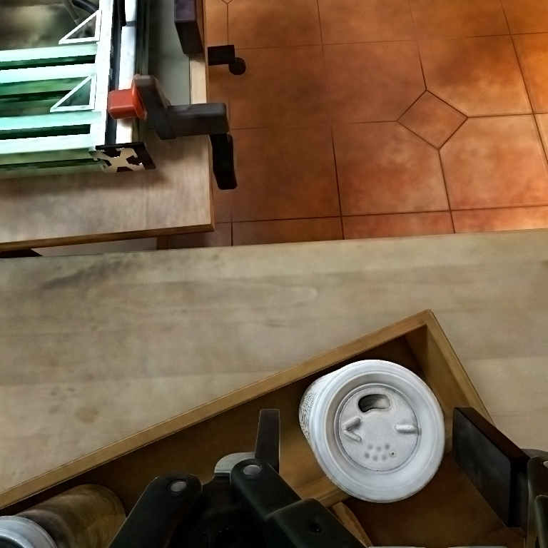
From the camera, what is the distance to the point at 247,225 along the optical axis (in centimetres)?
128.8

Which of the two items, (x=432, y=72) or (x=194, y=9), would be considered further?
(x=432, y=72)

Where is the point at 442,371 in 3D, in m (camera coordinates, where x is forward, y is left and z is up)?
(0.226, -0.097, -0.056)

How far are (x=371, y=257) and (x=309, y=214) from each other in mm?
1026

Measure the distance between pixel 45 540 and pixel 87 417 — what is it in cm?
10.3

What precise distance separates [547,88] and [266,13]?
1096 millimetres

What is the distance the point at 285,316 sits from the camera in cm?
27.7

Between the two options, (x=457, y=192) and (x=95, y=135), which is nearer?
(x=95, y=135)

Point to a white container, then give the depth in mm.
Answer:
(399, 452), 142 mm

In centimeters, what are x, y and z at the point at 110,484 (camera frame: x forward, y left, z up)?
(23.9, 10.0, -12.9)

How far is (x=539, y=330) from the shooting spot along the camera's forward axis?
0.887 feet

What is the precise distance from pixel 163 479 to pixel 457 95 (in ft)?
5.42

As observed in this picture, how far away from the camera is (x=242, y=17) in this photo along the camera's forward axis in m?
1.55

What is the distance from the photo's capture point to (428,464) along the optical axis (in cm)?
13.8

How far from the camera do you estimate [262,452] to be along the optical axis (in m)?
0.12

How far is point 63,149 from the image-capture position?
0.34 meters

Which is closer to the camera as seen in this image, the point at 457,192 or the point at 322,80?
the point at 457,192

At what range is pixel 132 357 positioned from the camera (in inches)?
10.65
